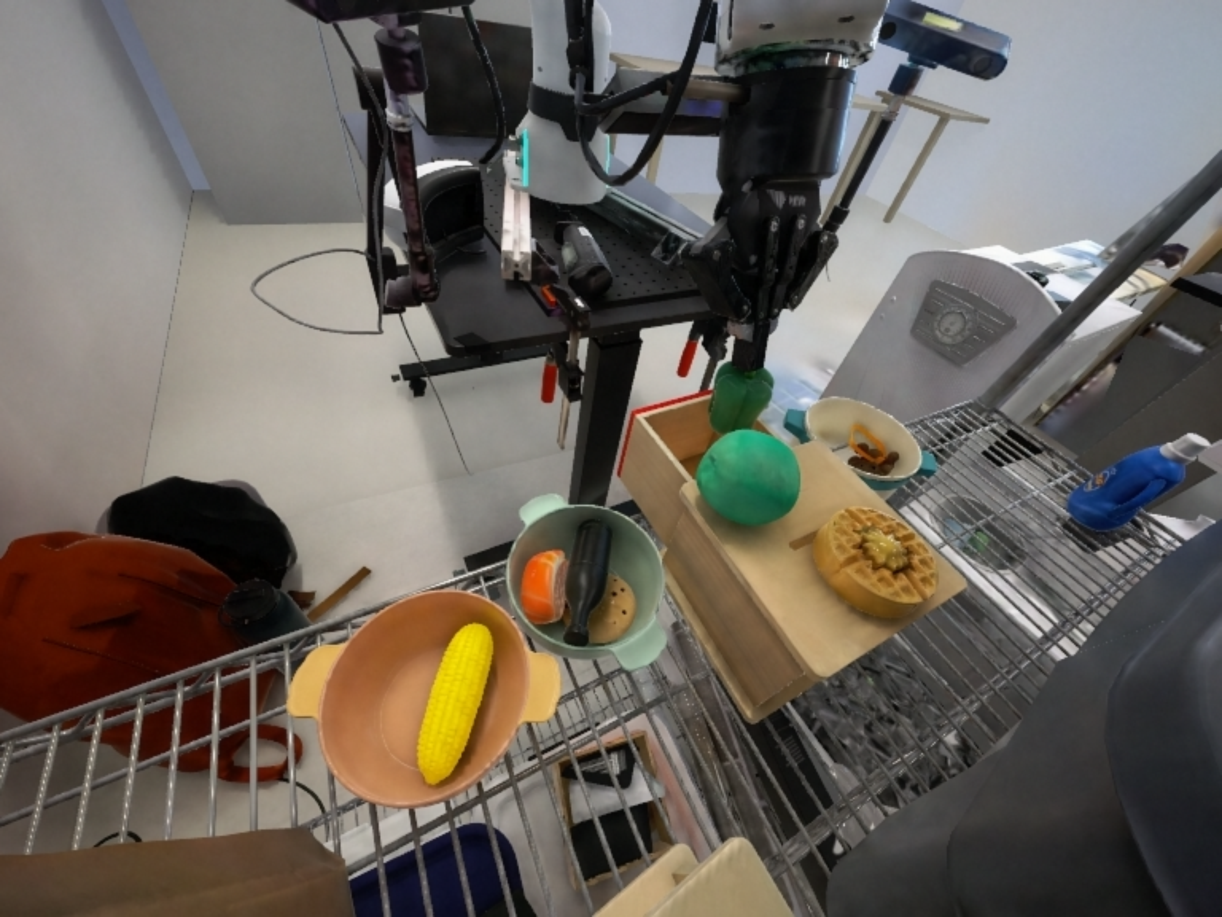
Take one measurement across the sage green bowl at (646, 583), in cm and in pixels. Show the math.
True span ~ 12.1 cm
Edges: (507, 563), (663, 600)
Span in the image = sqrt((663 - 507)**2 + (600 - 563)**2) = 160 px
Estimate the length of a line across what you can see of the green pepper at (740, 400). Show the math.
True span ~ 4.3 cm
Edges: (713, 394), (766, 407)
Span in the image = sqrt((766 - 713)**2 + (407 - 394)**2) = 55 px
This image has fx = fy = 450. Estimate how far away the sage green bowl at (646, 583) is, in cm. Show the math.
Depth = focal length * true span / span in the image = 450 * 12.1 / 160 = 34.0 cm
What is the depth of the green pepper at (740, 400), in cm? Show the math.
Depth = focal length * true span / span in the image = 450 * 4.3 / 55 = 35.2 cm
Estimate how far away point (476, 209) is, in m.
0.659
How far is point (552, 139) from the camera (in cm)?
68.4
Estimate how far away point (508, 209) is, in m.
0.683
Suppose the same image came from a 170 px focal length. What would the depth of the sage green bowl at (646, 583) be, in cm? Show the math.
Depth = focal length * true span / span in the image = 170 * 12.1 / 160 = 12.9 cm
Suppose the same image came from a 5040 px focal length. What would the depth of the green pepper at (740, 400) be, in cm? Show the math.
Depth = focal length * true span / span in the image = 5040 * 4.3 / 55 = 394.0 cm
